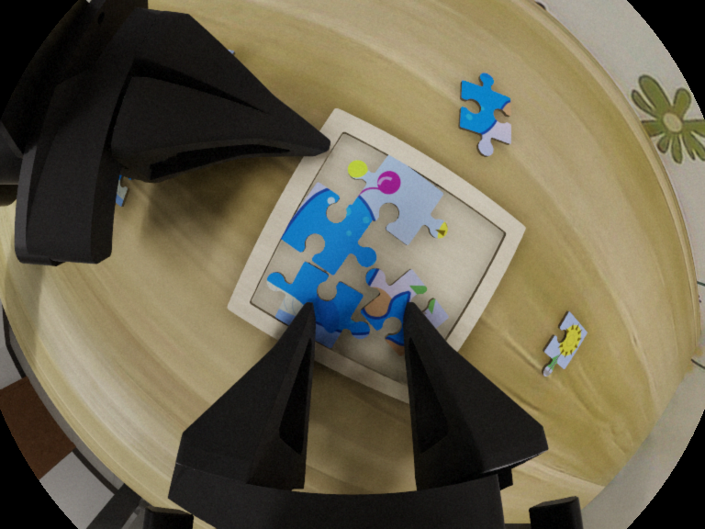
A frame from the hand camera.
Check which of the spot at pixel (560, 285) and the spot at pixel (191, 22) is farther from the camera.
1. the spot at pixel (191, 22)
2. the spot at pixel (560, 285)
2
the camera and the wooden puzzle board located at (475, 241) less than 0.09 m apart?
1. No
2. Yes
1
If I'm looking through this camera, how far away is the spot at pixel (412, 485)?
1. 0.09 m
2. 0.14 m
2
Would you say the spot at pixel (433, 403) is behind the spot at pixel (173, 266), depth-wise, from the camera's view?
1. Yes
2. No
2
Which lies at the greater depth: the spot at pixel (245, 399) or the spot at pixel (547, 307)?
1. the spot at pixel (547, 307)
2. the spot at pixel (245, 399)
1
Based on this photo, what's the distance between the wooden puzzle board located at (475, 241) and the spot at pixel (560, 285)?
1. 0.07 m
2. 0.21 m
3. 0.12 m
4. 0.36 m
1
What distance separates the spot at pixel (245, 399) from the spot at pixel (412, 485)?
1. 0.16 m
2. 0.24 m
1
